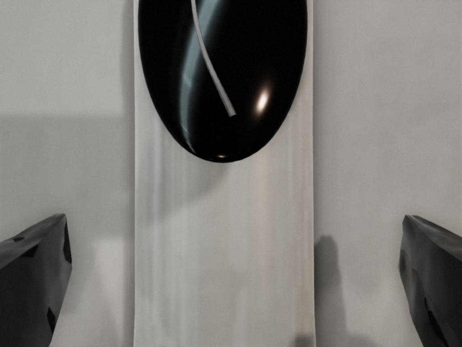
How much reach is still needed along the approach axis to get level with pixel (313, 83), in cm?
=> Approximately 4.6 cm
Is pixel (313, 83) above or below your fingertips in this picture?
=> Above
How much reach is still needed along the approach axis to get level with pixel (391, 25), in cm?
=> Approximately 5.5 cm
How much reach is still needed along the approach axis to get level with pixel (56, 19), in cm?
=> Approximately 5.4 cm
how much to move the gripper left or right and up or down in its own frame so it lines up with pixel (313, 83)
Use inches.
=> 0.8 in right; 0.8 in up
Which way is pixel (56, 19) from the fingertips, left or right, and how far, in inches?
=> 1.8 in left
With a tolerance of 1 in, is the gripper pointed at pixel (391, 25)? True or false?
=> False
